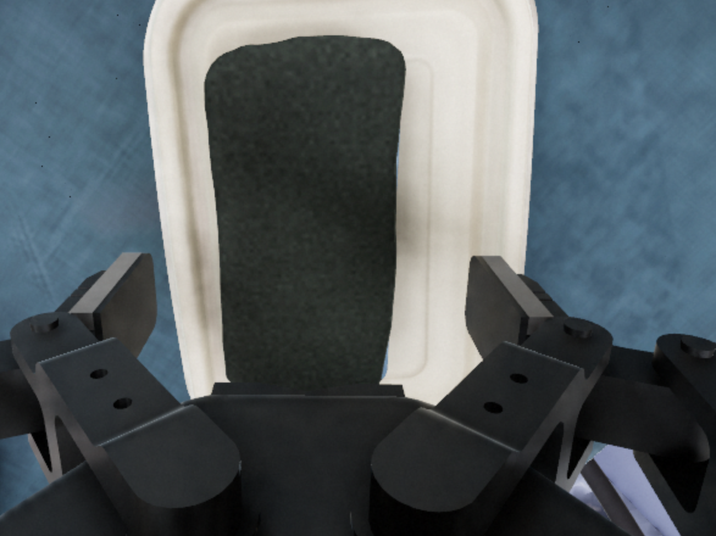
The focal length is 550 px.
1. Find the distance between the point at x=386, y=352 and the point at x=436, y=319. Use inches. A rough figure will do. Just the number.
1
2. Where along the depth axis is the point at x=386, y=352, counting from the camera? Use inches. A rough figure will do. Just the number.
7
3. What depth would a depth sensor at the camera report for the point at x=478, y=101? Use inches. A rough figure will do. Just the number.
7
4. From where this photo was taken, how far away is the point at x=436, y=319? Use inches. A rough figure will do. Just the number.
8
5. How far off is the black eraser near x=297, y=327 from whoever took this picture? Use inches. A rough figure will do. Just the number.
7
